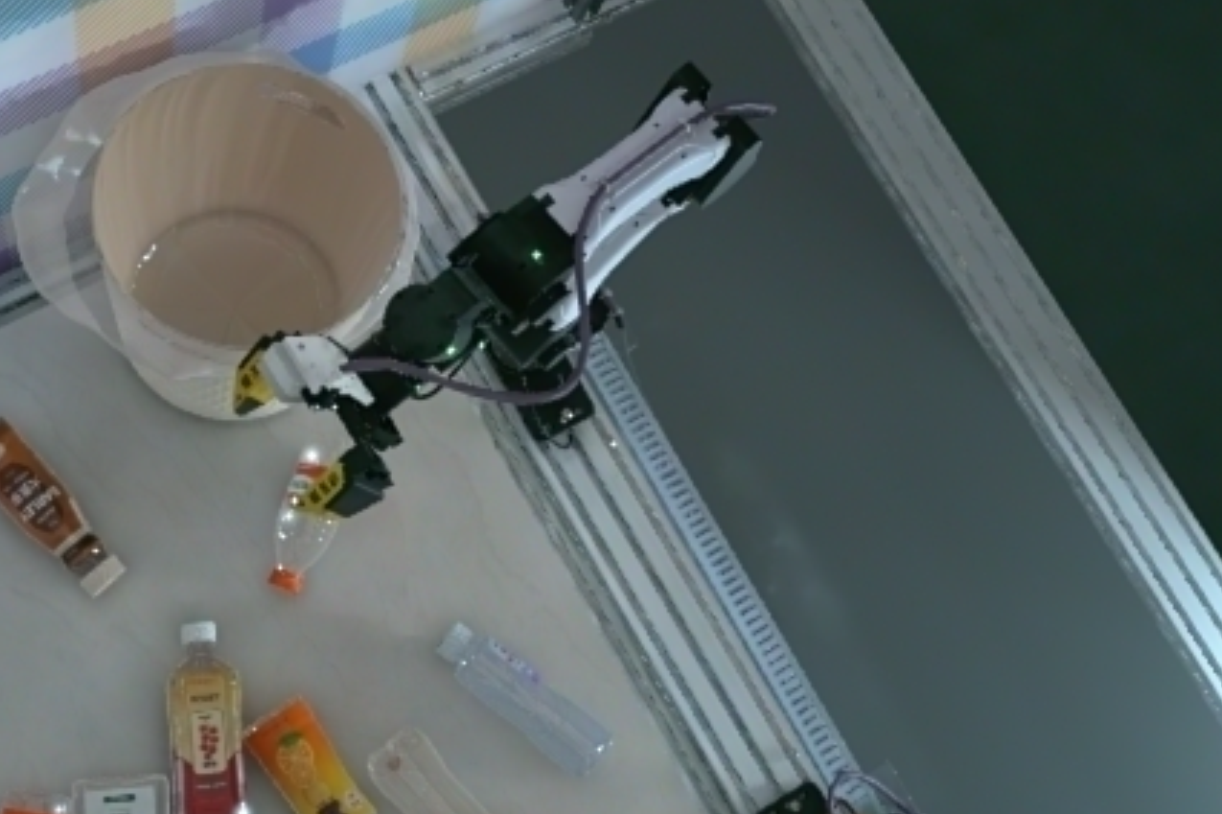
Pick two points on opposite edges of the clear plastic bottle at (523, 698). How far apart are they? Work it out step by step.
Physical size ≈ 16.4 cm
Endpoints: (459, 647), (599, 759)
Apparent size = sqrt((599 - 459)^2 + (759 - 647)^2) = 179 px
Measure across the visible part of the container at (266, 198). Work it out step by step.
Physical size ≈ 32.7 cm
Endpoints: (23, 264), (405, 161)
Apparent size = sqrt((405 - 23)^2 + (264 - 161)^2) = 396 px
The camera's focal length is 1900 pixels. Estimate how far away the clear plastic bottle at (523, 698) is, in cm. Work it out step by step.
Depth = focal length * physical size / apparent size = 1900 * 16.4 / 179 = 174.1 cm
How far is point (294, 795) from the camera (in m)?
1.689
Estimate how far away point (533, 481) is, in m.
1.894
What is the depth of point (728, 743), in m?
1.833
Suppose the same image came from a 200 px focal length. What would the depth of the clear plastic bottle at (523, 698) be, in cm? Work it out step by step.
Depth = focal length * physical size / apparent size = 200 * 16.4 / 179 = 18.3 cm
